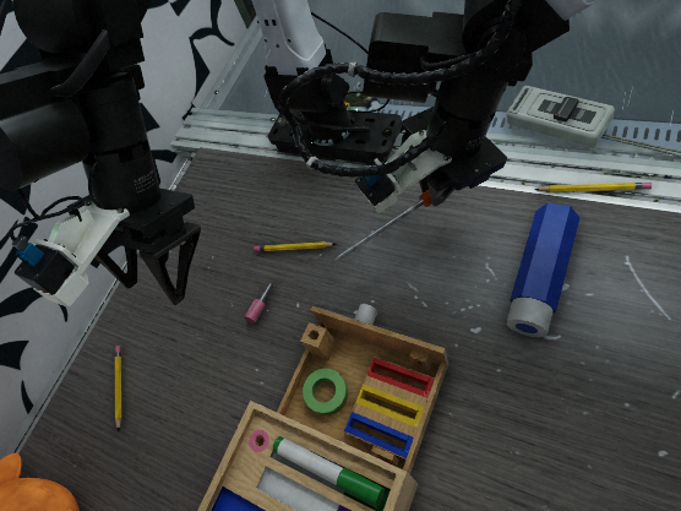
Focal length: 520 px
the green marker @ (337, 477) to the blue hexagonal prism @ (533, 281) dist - 28.4 cm
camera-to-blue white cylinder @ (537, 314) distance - 54.7 cm
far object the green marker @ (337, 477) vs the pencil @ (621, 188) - The pencil
